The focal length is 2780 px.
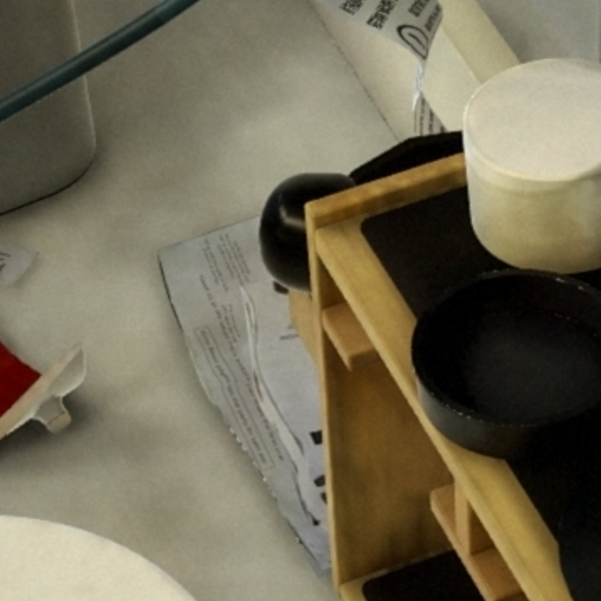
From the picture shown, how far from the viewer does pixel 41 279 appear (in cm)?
121.2

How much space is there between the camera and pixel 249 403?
1140 mm

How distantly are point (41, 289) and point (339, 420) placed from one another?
24.4cm

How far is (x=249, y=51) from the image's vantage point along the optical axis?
51.86 inches

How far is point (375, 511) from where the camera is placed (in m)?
1.04

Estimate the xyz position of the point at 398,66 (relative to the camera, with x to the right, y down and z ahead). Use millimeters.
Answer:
(44, -104, 1229)

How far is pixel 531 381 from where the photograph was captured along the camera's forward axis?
0.87m

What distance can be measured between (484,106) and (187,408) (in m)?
0.28

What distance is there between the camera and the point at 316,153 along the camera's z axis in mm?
1260

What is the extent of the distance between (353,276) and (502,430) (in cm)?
9.9

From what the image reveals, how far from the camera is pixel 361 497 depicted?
1.04 m

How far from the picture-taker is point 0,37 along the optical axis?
3.875 feet

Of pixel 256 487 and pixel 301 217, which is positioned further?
pixel 256 487

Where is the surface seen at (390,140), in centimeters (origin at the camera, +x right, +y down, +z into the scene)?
(4.1, -7.3, 126.4)

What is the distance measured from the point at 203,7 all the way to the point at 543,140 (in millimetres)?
475
